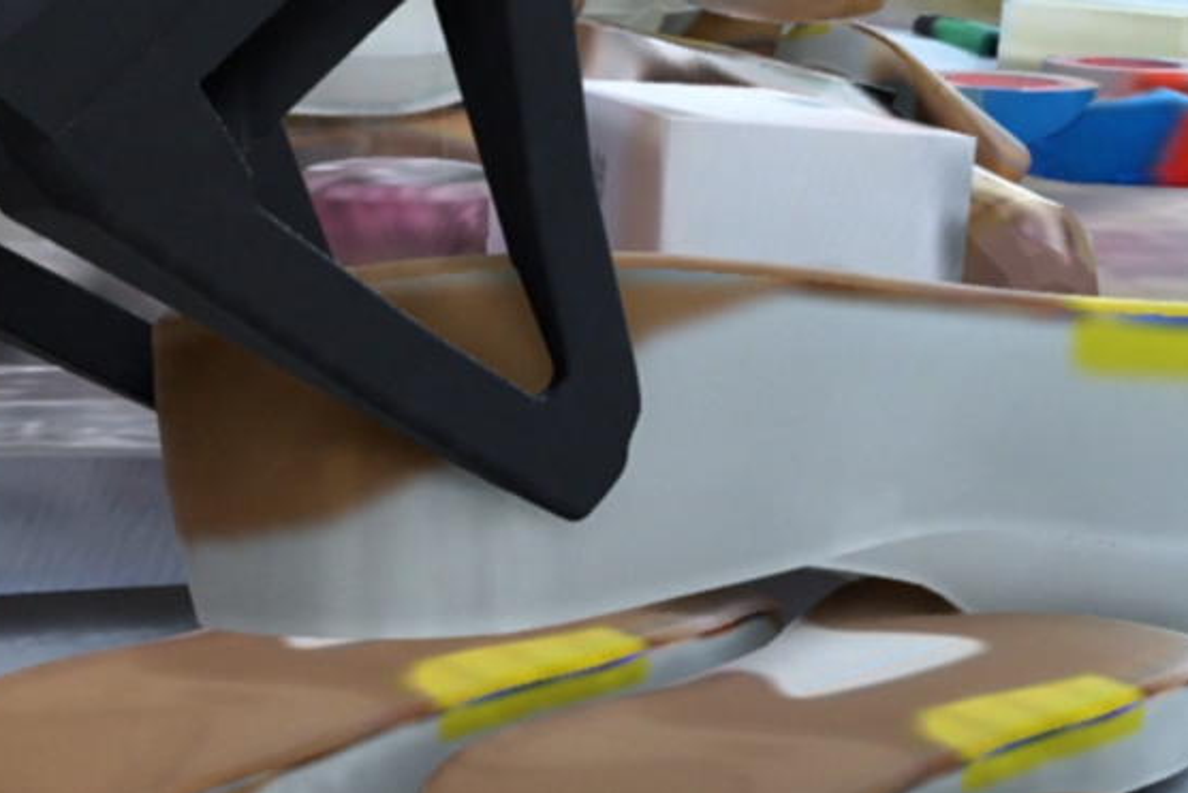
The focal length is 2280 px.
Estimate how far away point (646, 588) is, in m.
0.268
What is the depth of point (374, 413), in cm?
24.4
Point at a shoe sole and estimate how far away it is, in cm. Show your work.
Pixel: (934, 381)
Edge pixels: (771, 263), (799, 566)
Size in the image = √((799 - 771)² + (566 - 263)²) = 304 px
Actual size ≈ 3.7 cm
Distance = focal length × actual size / size in the image = 2280 × 3.7 / 304 = 27.8 cm
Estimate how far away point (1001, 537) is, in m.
0.554
